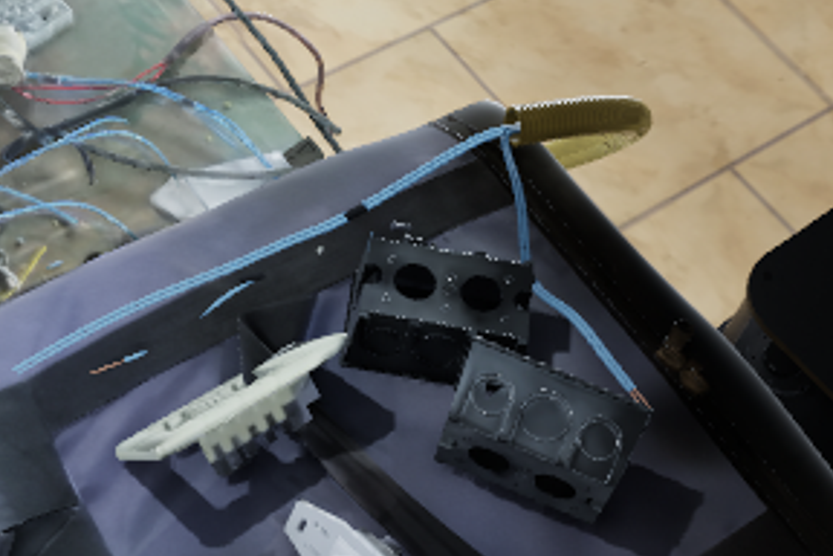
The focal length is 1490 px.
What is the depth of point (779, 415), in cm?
85.8
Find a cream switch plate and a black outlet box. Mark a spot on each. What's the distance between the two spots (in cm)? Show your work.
Cream switch plate: pixel (279, 377), depth ≈ 73.2 cm
Black outlet box: pixel (394, 322), depth ≈ 78.1 cm
Difference across the image ≈ 6.4 cm
Depth difference = 78.1 - 73.2 = 4.9 cm
Distance = √(difference across the image² + depth difference²) = √(6.4² + 4.9²) = 8.1 cm
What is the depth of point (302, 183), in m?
0.881
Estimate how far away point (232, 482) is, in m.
0.767
